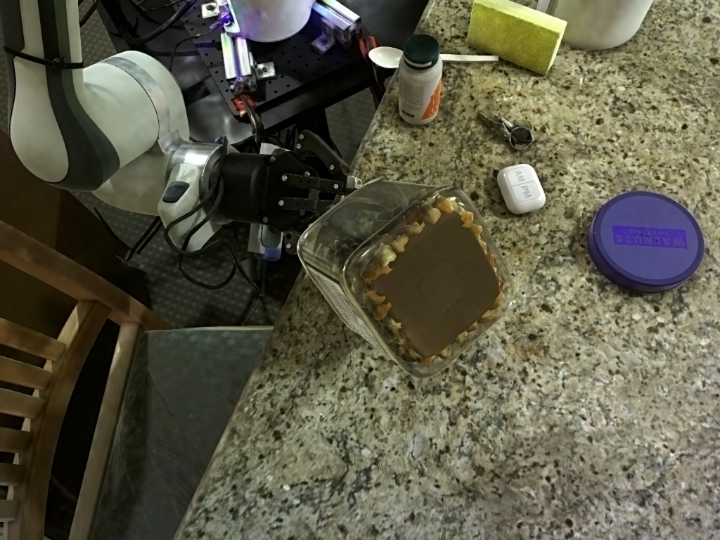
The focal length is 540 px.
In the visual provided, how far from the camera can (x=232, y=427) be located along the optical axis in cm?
55.9

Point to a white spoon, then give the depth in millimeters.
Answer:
(384, 58), 731 millimeters

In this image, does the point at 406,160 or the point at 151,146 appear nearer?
the point at 151,146

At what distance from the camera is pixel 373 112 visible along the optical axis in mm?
1887

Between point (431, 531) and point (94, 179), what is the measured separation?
45.7 centimetres

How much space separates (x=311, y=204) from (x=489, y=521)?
1.140ft

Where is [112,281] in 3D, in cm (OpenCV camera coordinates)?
(-77.6, 3.6, 170.6)

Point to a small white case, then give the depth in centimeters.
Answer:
[524,198], 61.0 centimeters

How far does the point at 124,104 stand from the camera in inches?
20.47

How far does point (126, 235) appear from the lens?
1.766m

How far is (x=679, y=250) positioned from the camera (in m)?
0.574

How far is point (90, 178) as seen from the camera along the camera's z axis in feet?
1.666

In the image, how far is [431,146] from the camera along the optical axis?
0.672m

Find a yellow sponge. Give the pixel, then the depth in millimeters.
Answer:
(523, 27), 658 millimeters

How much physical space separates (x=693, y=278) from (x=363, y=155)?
395 millimetres

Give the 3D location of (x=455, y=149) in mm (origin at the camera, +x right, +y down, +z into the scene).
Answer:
(117, -148, 668)

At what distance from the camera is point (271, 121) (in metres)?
0.984

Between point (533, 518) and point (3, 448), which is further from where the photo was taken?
point (3, 448)

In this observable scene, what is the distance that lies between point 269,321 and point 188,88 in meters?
0.775

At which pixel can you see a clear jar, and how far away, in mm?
(421, 313), 402 mm

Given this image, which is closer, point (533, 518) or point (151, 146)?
point (533, 518)
